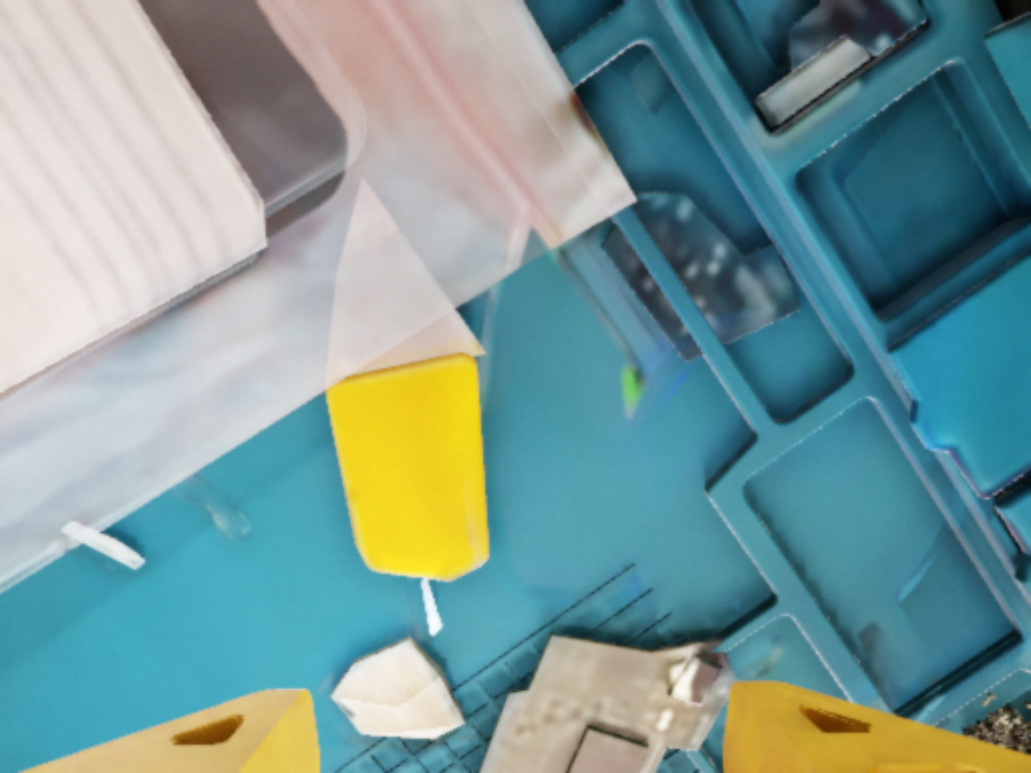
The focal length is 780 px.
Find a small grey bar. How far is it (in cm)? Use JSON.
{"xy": [844, 57], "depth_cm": 14.1}
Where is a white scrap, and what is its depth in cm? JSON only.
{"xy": [417, 699], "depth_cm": 15.8}
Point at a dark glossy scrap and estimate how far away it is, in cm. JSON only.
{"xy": [878, 21], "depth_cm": 13.8}
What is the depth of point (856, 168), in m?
0.149
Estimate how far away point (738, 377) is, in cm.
15.2
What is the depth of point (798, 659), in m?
0.168
